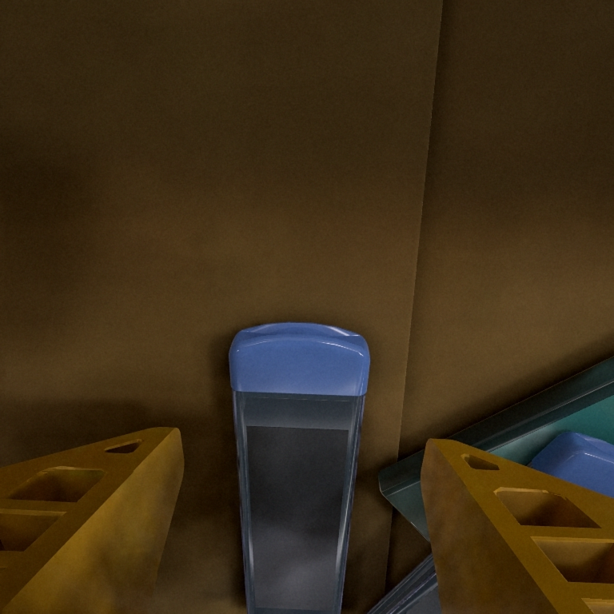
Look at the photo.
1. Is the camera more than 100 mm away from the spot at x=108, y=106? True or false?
False
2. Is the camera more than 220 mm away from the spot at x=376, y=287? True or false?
False
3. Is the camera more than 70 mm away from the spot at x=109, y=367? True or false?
True
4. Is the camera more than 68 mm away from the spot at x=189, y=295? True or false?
True
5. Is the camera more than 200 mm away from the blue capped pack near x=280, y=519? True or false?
False
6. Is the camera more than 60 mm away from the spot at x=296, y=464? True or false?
True
